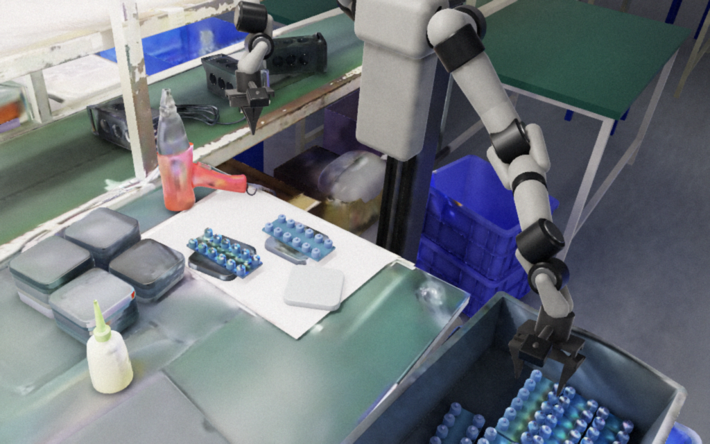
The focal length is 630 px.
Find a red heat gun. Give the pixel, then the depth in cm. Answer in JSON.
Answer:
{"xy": [172, 175], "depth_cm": 144.7}

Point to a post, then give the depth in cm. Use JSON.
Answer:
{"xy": [126, 23], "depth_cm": 134.2}

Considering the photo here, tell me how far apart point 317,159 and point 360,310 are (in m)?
1.60

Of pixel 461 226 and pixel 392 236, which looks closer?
pixel 392 236

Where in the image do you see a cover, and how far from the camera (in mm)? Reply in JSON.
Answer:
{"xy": [106, 229], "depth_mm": 1313}

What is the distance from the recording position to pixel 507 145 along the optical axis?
1232 millimetres

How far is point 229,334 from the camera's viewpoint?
1.21 m

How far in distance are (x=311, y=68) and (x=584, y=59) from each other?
1.16 meters

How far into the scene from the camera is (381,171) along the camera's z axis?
2659 millimetres

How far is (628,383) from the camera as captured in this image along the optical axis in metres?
1.08

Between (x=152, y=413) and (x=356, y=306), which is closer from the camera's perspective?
(x=152, y=413)

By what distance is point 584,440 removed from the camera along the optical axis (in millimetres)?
1063

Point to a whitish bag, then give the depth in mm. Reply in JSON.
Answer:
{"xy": [367, 166], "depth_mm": 2624}

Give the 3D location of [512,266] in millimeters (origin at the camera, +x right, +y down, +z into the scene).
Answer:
(554, 158, 2211)

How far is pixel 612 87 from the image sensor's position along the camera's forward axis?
235.1cm

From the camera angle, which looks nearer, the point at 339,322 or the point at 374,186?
the point at 339,322

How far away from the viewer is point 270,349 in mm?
1189

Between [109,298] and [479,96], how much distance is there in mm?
807

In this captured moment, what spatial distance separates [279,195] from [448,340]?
141.8cm

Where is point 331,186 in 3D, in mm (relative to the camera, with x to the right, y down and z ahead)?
(-95, -143, 2560)

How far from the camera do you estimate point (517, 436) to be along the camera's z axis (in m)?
1.08
